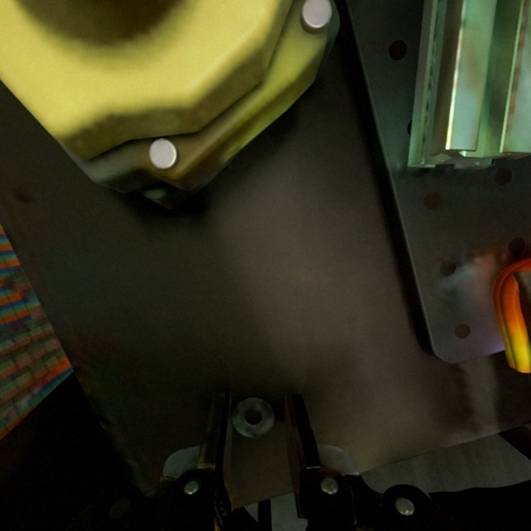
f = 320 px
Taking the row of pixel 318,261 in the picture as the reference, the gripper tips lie below it.
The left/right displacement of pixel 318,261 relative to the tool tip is 2.4 centimetres to the right.
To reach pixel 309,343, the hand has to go right.
